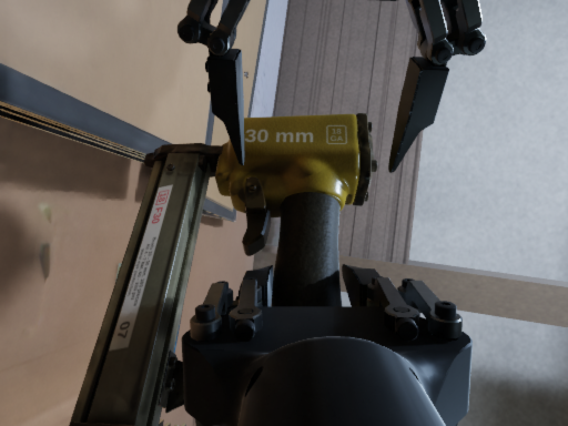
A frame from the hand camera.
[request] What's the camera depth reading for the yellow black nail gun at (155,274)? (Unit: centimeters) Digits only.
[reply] 20.9
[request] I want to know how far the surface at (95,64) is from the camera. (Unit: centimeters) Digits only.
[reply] 23.9
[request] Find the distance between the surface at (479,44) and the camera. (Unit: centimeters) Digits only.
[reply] 15.3
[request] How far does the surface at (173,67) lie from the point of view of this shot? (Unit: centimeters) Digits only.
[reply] 33.3
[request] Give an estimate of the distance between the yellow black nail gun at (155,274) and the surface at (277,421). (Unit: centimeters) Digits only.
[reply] 16.1
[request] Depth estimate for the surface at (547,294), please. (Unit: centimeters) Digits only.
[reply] 95.4
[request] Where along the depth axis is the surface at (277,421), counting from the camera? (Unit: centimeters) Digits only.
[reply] 6.6
